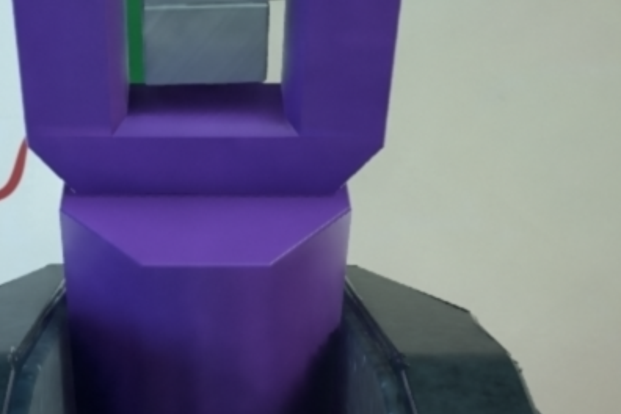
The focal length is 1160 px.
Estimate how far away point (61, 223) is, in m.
0.079
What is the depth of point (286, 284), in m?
0.076
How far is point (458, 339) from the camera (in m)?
0.074
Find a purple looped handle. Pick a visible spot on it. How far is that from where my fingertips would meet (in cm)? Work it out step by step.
Where the fingertips would meet: at (201, 287), depth ~ 10.2 cm
Purple looped handle: at (170, 361), depth ~ 7.9 cm
Forward = object depth - fingertip depth = 7.9 - 10.2 = -2.3 cm
Right of the fingertips ~ -0.2 cm
Down from the fingertips ~ 0.2 cm
Distance = sqrt(forward**2 + right**2 + down**2) = sqrt((-2.3)**2 + (-0.2)**2 + 0.2**2) = 2.3 cm
